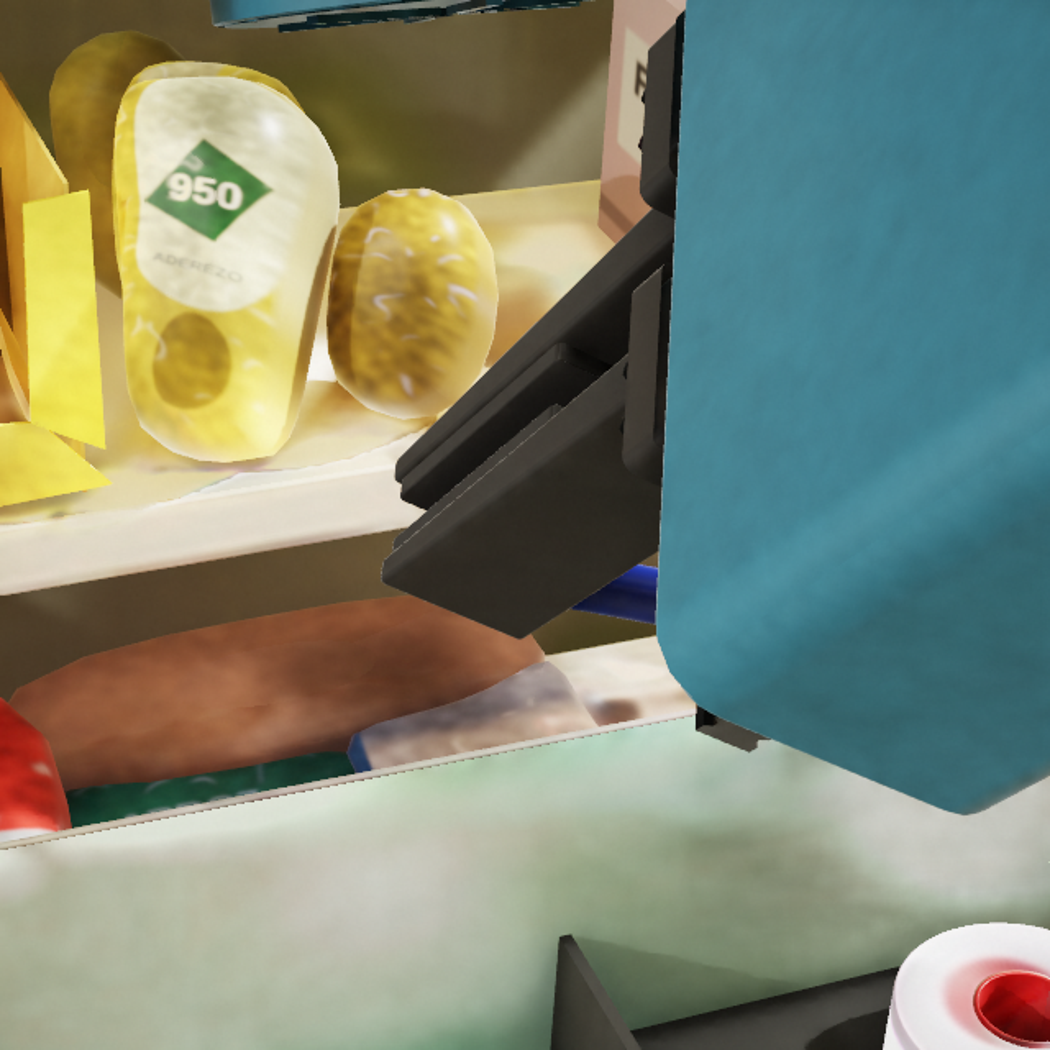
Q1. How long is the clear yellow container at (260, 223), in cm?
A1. 17.8 cm

